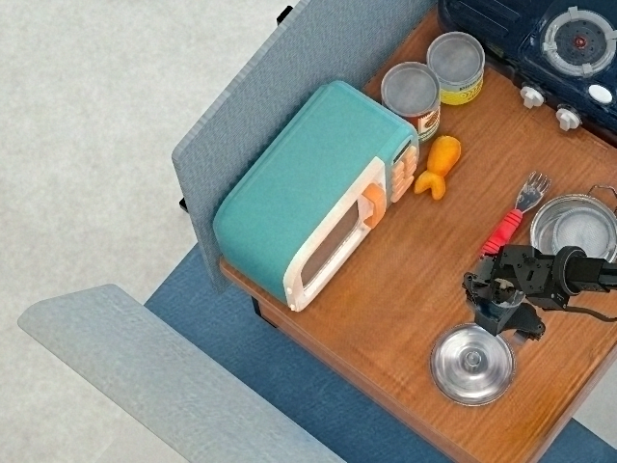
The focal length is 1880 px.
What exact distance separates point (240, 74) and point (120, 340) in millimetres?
332

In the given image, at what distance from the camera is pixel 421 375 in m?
2.072

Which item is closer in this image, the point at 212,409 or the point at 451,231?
the point at 212,409

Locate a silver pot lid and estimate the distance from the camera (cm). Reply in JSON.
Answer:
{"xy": [462, 355], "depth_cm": 206.2}

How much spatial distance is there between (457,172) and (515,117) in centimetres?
9.6

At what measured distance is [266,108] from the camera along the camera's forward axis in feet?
6.480

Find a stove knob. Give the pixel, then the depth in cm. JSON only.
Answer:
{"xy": [532, 95], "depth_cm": 214.8}

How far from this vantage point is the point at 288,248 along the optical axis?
1.976m

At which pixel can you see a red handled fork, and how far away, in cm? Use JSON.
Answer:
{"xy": [511, 220], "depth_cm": 211.4}

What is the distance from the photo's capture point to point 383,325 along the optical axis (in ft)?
6.871

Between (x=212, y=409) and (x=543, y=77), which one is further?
(x=543, y=77)

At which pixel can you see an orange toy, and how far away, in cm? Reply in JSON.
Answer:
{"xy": [442, 148], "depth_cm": 214.0}

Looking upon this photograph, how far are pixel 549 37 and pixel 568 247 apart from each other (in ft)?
1.382

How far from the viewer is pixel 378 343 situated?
6.847 ft

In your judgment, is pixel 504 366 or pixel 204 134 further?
pixel 504 366

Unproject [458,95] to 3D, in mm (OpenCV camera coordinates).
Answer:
(172, -155, 2160)

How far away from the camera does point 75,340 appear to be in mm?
1989

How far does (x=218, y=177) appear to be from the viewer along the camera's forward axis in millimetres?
1978

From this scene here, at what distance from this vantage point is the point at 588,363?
2.066 meters

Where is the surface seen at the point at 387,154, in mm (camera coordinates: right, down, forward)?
(84, -81, 2003)

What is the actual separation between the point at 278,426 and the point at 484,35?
52.2 cm
